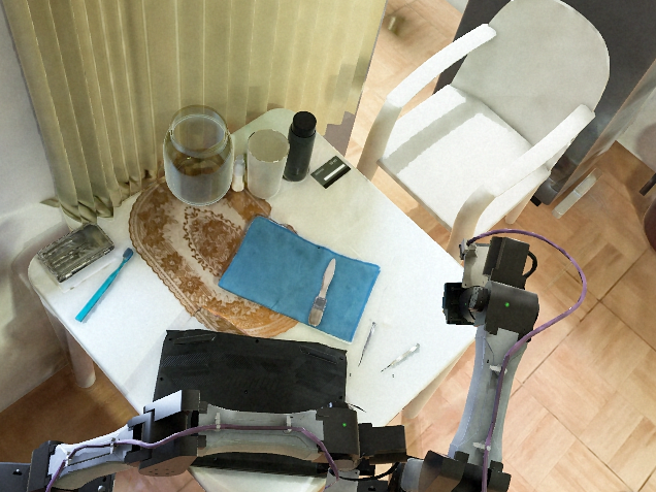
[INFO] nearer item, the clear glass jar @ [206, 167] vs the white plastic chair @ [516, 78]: clear glass jar
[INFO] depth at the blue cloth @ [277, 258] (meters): 1.59
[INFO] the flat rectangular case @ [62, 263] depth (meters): 1.50
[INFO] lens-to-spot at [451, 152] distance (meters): 2.15
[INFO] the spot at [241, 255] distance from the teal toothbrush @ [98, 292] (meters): 0.30
